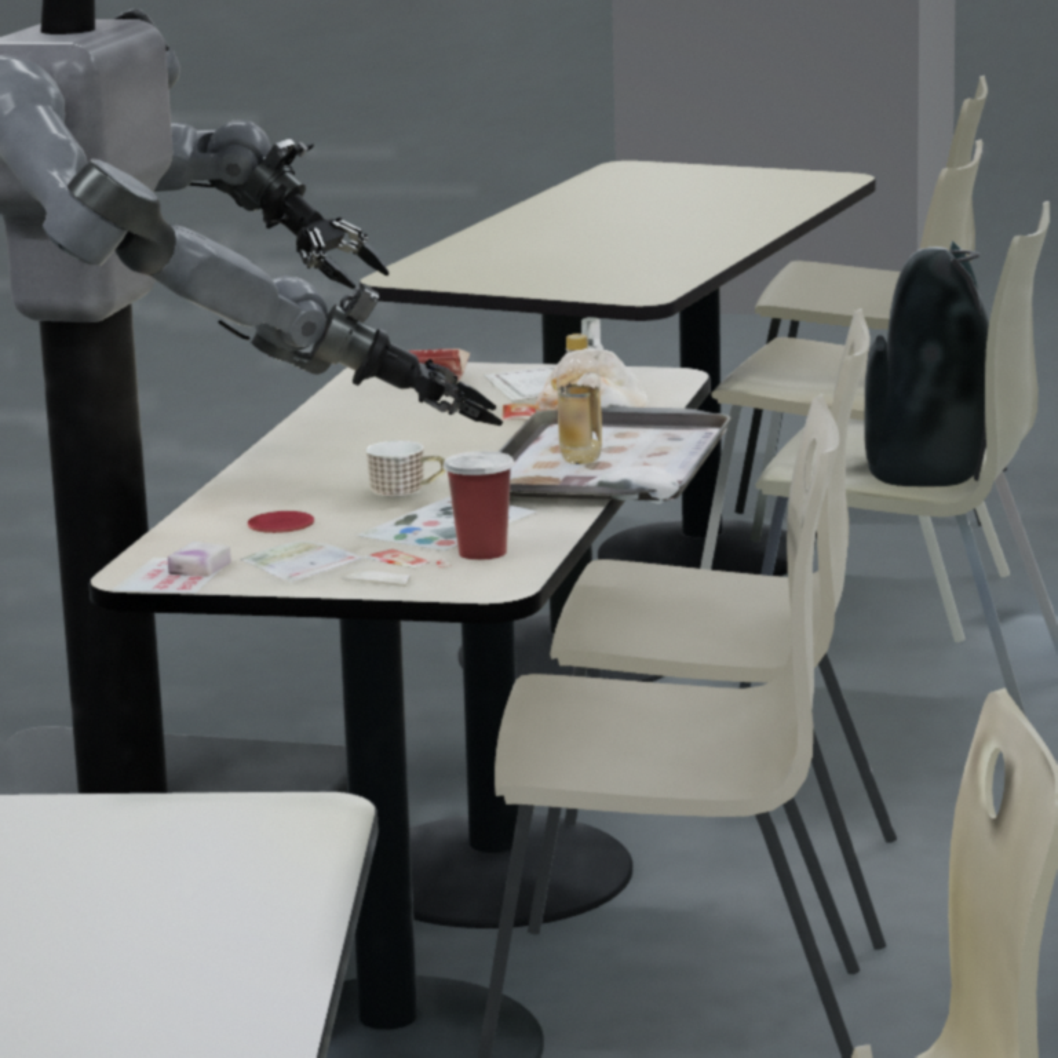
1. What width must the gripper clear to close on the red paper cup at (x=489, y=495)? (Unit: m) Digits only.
0.07
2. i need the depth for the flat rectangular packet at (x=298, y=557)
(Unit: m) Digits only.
4.11
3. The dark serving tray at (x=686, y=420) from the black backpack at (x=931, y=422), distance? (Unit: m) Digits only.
0.81
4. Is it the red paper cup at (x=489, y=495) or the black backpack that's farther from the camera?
black backpack
